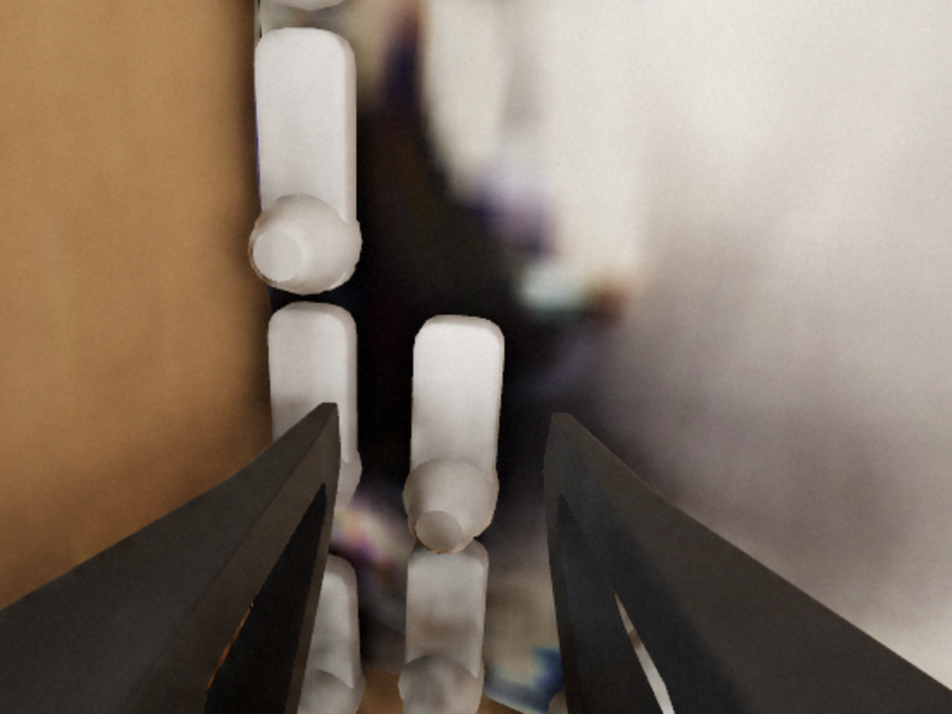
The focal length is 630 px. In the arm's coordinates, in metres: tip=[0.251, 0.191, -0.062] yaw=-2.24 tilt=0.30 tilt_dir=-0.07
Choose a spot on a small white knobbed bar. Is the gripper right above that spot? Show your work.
Small white knobbed bar: at (463, 403)
Where the gripper would land: (448, 420)
Offset right in the image ≈ 0.003 m
Offset up in the image ≈ 0.005 m
Image right, in the arm's axes = (cos(yaw), sin(yaw)) = (cos(-2.24), sin(-2.24)) = (-0.620, -0.784)
Image up, in the arm's axes = (-sin(yaw), cos(yaw)) = (0.784, -0.620)
Move = offset right × image right + offset up × image up = 0.003 × (-0.620, -0.784) + 0.005 × (0.784, -0.620) = (0.002, -0.005) m
Goal = tip + move = (0.251, 0.191) + (0.002, -0.005) = (0.253, 0.186) m
Length of the move = √(0.002² + (-0.005)²) = 0.005 m
Lined up (within 0.02 m)? 0.005 < 0.02, so yes
